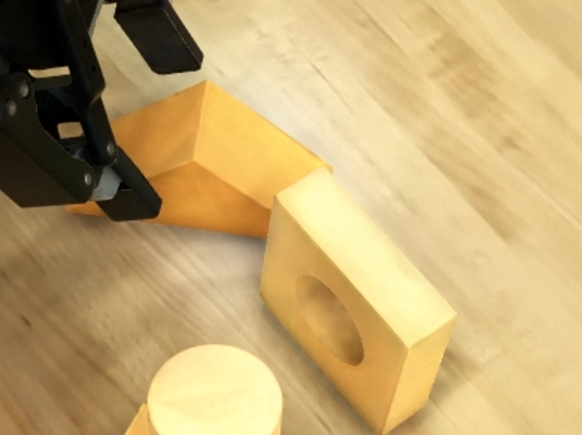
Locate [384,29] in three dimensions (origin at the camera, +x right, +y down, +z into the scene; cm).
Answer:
(4.1, -8.2, 69.1)

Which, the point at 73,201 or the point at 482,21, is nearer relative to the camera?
the point at 73,201

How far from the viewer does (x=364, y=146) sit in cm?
65.8

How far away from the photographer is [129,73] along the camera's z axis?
26.37 inches

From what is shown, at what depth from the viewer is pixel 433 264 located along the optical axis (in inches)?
24.83

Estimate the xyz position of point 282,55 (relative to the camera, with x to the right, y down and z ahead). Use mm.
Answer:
(-4, -69, 680)

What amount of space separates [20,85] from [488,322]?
0.706 ft

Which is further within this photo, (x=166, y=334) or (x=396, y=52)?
(x=396, y=52)

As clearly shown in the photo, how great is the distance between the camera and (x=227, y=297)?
2.025 feet

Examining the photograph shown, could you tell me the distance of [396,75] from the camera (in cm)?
67.8

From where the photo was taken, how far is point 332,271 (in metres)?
0.55

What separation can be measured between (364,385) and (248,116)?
0.12m

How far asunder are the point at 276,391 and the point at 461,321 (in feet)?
0.54

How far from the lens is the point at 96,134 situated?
545 mm

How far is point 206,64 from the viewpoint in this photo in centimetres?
67.5

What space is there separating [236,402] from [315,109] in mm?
224

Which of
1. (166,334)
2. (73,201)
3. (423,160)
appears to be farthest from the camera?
(423,160)
